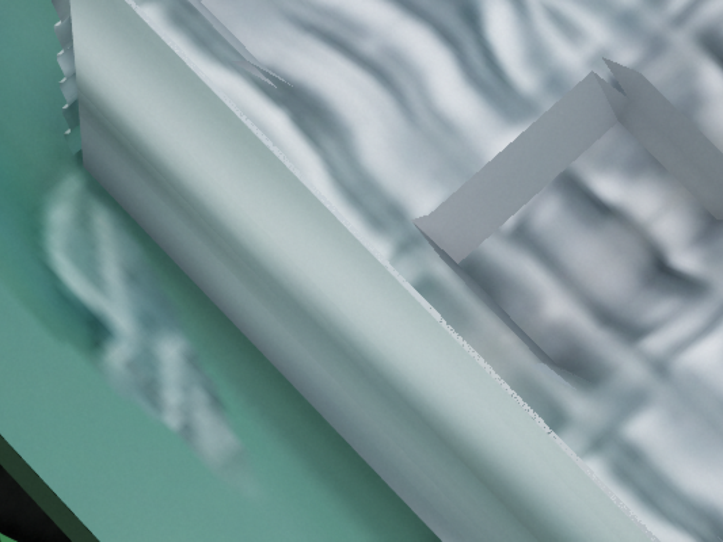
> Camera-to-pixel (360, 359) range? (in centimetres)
52.6 centimetres
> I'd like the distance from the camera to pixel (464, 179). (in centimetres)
47.9 centimetres
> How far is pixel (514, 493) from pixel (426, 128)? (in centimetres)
6.7 centimetres
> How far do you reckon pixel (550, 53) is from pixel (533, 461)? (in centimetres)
6.5 centimetres
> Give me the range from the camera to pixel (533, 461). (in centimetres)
48.4 centimetres
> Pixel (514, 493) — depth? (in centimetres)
50.7 centimetres
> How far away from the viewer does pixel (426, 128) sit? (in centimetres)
48.2 centimetres
